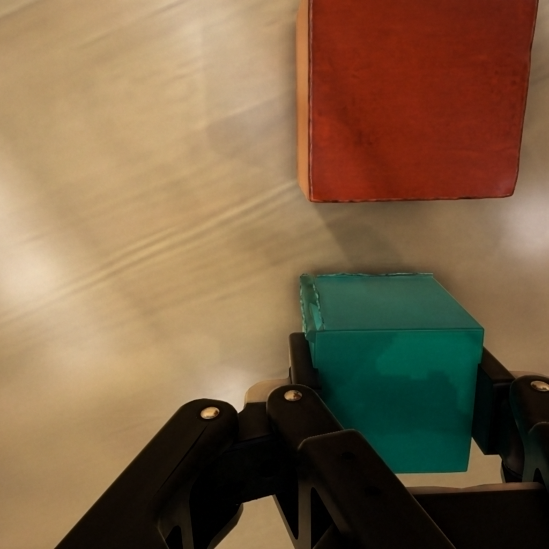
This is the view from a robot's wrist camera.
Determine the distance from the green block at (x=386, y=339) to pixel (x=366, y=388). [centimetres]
1.5 centimeters

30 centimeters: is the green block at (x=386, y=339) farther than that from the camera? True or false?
False

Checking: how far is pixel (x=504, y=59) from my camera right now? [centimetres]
11.4 centimeters

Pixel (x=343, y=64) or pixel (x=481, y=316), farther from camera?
Pixel (x=481, y=316)

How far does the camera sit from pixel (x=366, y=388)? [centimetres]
13.6 centimeters

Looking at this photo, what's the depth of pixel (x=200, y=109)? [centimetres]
16.4 centimeters

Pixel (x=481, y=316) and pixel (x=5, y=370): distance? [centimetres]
17.5 centimeters

